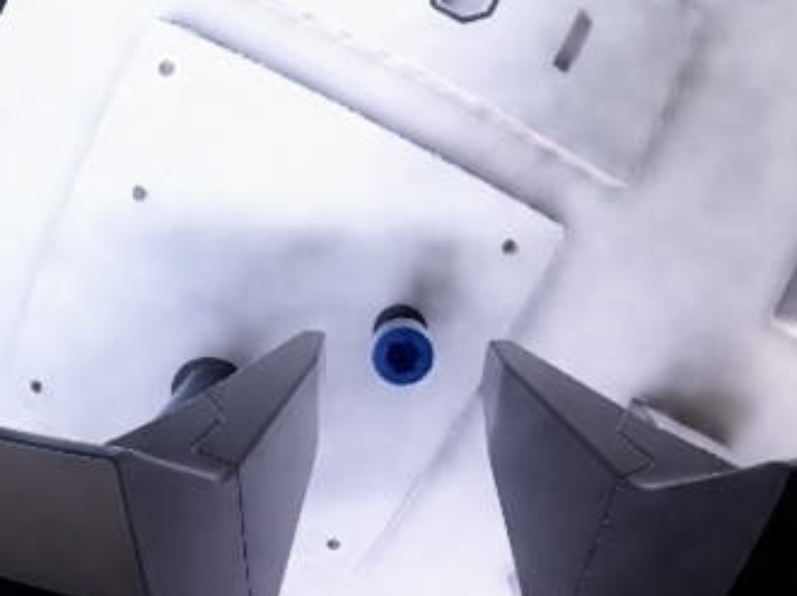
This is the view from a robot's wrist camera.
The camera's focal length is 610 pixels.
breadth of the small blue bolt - 13 millimetres
